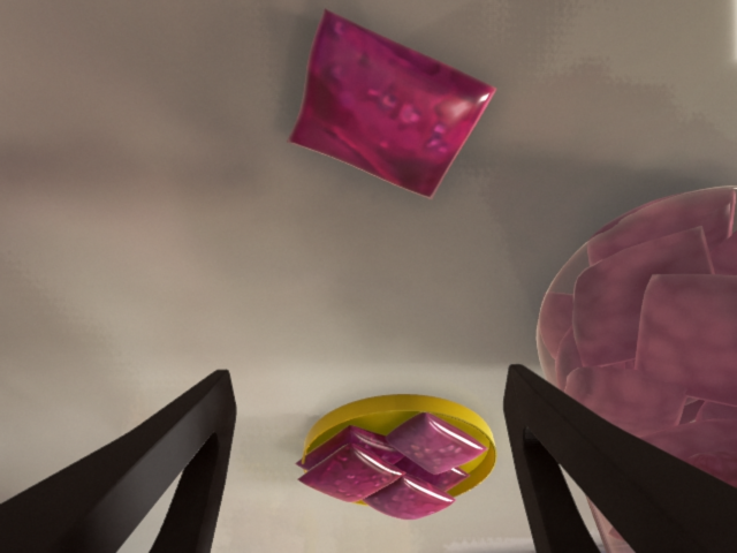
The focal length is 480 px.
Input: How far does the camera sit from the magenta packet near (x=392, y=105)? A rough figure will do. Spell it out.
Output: fourteen centimetres
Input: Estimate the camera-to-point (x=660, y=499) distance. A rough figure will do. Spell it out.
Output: six centimetres
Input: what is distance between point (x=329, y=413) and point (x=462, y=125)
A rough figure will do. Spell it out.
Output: seventeen centimetres
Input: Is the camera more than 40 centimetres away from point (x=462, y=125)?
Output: no
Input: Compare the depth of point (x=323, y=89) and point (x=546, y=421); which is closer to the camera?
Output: point (x=546, y=421)
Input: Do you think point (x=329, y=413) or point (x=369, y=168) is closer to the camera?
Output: point (x=369, y=168)
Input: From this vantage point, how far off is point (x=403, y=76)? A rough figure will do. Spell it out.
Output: fourteen centimetres
